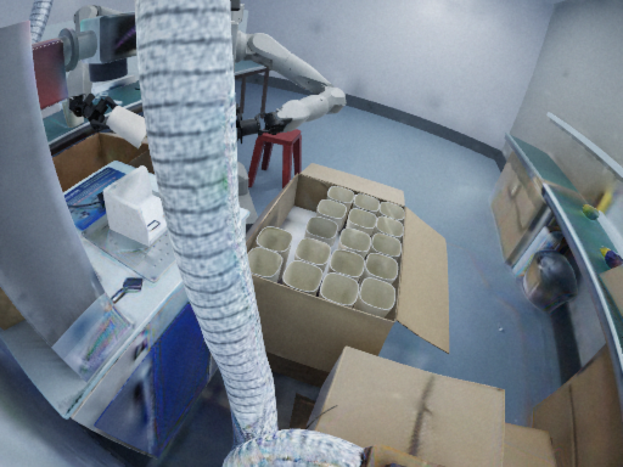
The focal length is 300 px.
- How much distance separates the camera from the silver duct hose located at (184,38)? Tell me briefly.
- Roughly 252 millimetres from the viewpoint.
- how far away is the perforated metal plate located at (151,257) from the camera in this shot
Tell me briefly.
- Its depth is about 655 millimetres.
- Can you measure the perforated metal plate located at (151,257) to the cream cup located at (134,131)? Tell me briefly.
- Around 552 millimetres, point to point.
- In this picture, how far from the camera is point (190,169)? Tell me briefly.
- It's about 335 millimetres away.
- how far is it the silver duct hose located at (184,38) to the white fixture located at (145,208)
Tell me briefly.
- roughly 623 millimetres
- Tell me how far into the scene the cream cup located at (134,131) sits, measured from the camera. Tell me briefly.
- Roughly 903 millimetres from the viewpoint.
